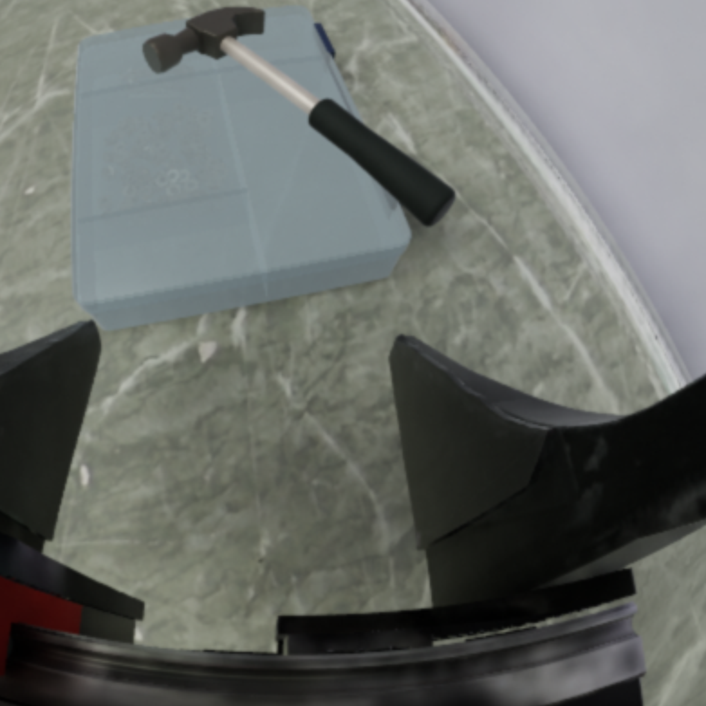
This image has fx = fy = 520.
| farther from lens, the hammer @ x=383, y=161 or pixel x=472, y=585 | hammer @ x=383, y=161 |
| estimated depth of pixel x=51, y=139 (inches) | 9.4 |
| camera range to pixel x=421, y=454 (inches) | 5.0 |
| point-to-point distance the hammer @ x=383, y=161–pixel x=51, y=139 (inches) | 7.5 |
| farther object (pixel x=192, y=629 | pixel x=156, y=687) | pixel x=192, y=629 |
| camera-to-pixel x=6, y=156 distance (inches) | 9.1 |
